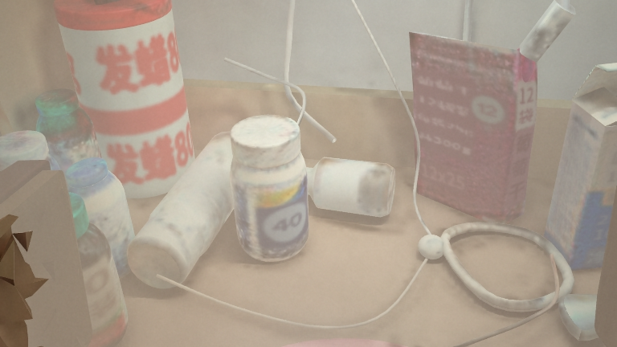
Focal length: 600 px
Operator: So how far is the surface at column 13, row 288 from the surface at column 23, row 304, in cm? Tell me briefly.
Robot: 0.2 cm or so.
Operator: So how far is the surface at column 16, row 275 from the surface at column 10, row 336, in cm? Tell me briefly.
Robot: 0.5 cm or so.
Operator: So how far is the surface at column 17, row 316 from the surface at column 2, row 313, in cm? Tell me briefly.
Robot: 0.2 cm or so.
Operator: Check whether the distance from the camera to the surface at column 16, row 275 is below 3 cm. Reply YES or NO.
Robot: NO.
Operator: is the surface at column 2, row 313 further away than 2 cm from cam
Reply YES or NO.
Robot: YES.
